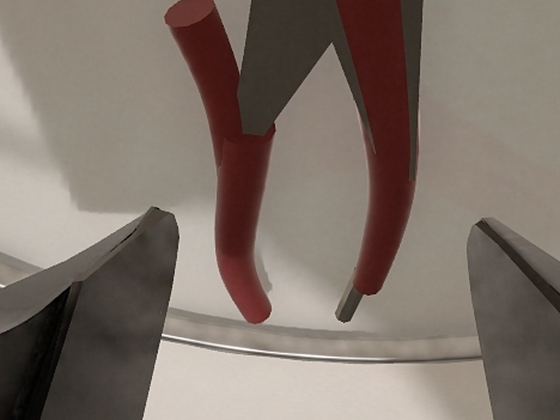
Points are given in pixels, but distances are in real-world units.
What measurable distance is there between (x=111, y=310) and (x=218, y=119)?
1.72 inches

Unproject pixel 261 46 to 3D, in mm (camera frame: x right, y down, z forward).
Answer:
(-3, -31, 116)

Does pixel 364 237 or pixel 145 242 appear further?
pixel 364 237

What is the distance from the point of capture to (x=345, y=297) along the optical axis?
19.0cm

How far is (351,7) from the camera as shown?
4.07 inches

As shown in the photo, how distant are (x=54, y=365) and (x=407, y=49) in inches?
3.06

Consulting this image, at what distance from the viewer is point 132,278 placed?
12.1 centimetres

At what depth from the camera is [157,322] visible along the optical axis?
0.140 meters

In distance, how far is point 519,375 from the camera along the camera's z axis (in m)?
0.111

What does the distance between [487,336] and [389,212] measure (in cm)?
3.6

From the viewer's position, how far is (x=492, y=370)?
0.425 feet

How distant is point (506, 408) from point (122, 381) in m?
0.073

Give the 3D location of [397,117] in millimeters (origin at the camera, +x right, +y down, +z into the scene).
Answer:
(24, -18, 123)

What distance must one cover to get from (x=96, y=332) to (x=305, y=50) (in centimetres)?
6.2

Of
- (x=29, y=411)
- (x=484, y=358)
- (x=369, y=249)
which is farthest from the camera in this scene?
(x=369, y=249)

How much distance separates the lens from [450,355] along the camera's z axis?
0.214 metres

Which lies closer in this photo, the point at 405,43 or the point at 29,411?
the point at 29,411

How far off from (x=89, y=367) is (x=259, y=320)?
0.096m

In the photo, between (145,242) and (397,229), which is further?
(397,229)

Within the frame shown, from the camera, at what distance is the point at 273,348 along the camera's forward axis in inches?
8.50

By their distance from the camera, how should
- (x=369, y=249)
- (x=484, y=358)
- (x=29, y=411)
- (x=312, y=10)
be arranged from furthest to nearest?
(x=369, y=249) > (x=484, y=358) > (x=312, y=10) > (x=29, y=411)

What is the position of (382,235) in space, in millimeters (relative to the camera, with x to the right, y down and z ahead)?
(26, 6, 156)

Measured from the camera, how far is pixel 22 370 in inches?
3.41
